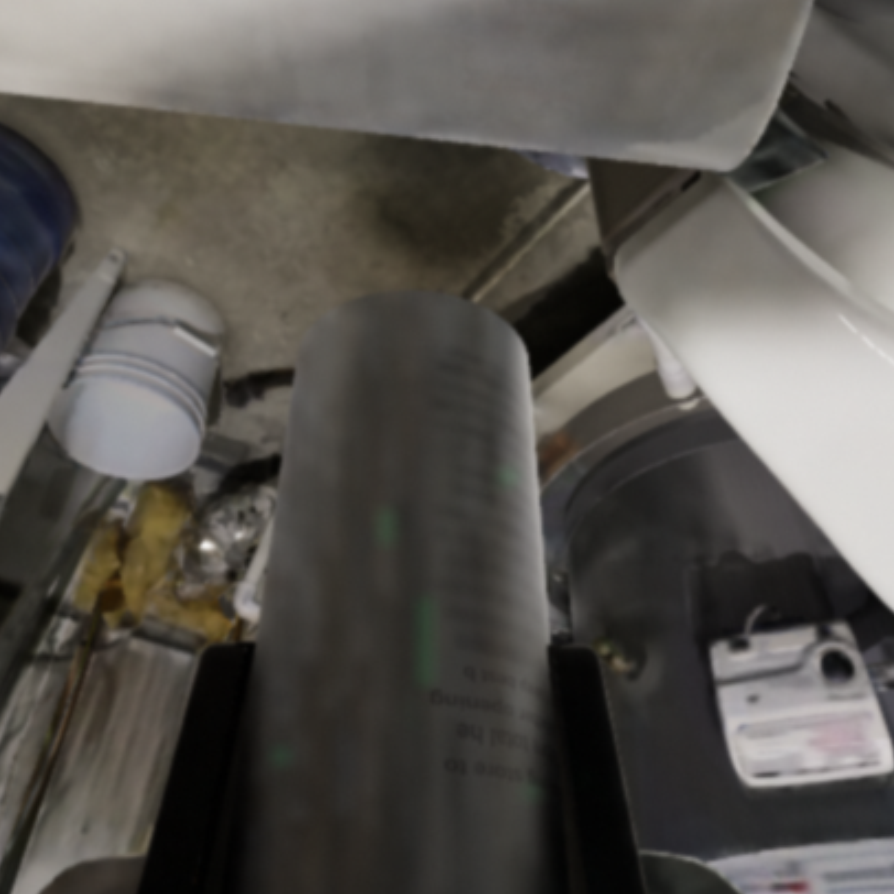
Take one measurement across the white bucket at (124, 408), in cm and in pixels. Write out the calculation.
Physical size ≈ 34.1 cm
Edge pixels: (107, 475), (198, 292)
Size in the image = √((198 - 107)² + (475 - 292)²) = 204 px
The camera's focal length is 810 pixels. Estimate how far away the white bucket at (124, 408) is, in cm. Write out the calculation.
Depth = focal length · physical size / size in the image = 810 · 34.1 / 204 = 135.4 cm
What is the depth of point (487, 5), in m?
0.195
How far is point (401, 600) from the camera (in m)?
0.097
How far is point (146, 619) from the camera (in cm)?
144.2
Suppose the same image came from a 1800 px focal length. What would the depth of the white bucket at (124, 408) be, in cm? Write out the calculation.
Depth = focal length · physical size / size in the image = 1800 · 34.1 / 204 = 300.9 cm
